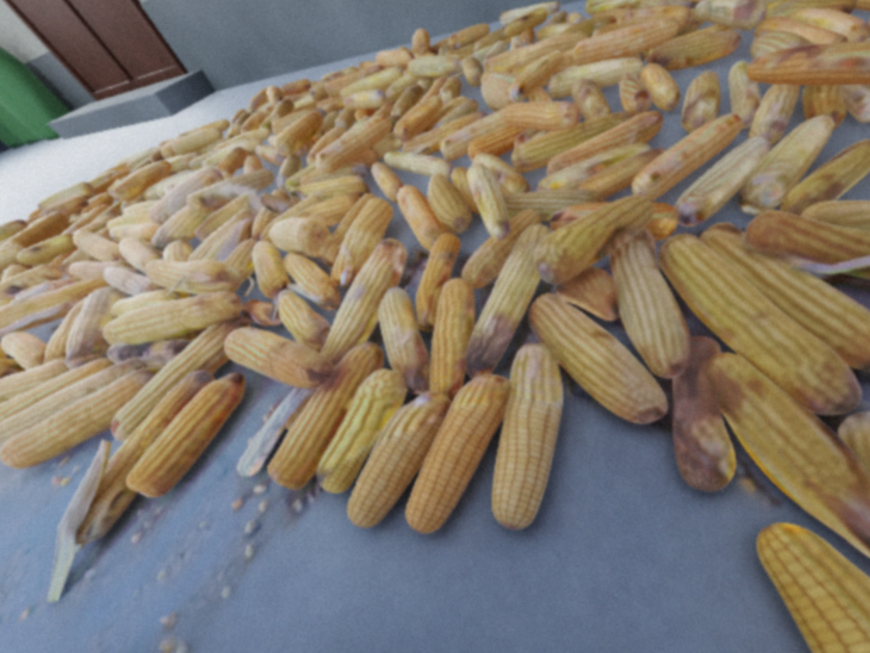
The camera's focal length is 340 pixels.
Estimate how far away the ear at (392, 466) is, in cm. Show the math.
Real size ≈ 12.8 cm
Opposite edges: (362, 527), (430, 391)
Apparent size = sqrt((430 - 362)^2 + (527 - 391)^2) = 152 px
Distance = focal length * real size / apparent size = 340 * 12.8 / 152 = 28.6 cm
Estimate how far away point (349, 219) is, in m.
0.566
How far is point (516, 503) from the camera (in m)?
0.248
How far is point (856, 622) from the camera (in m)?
0.172
